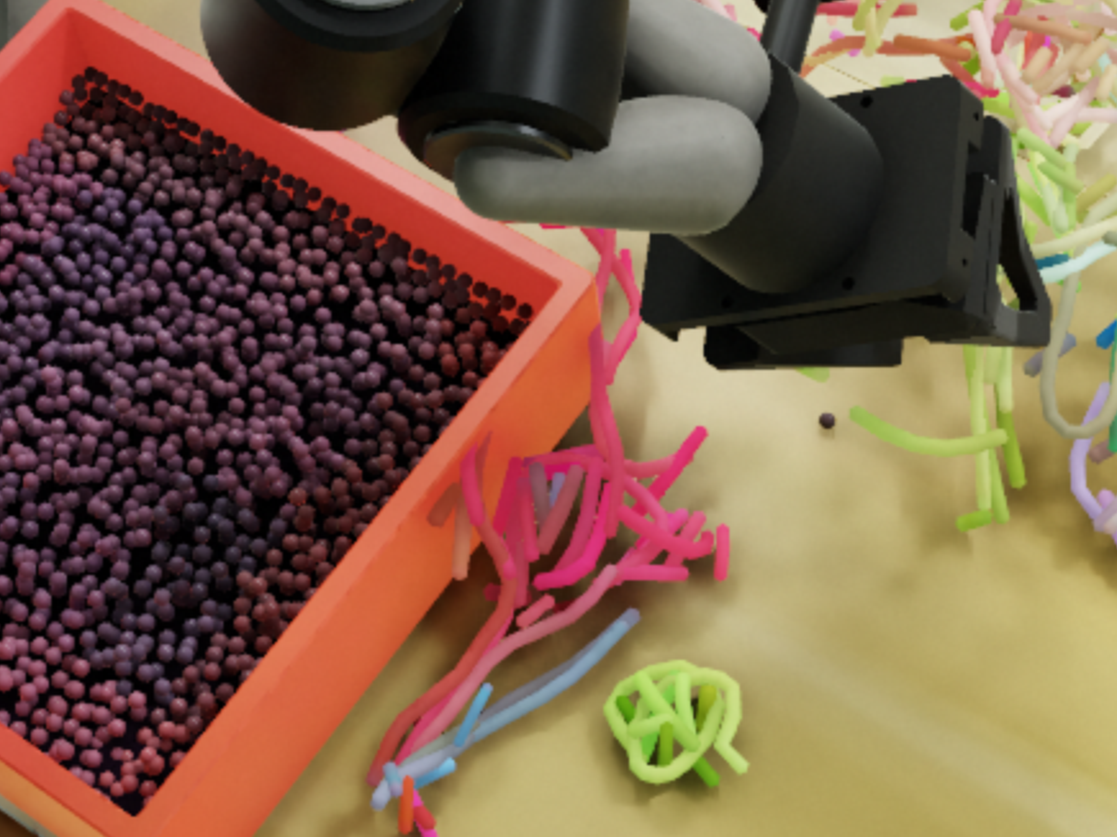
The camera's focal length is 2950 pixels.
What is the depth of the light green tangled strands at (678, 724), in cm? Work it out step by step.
Real size ≈ 3.9 cm
Edges: (614, 731), (739, 719)
Size in the image = √((739 - 614)² + (731 - 719)²) = 126 px
Depth = focal length · real size / size in the image = 2950 · 3.9 / 126 = 91.3 cm
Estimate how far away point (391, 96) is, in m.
0.770
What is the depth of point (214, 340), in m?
0.987
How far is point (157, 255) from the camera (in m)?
1.030
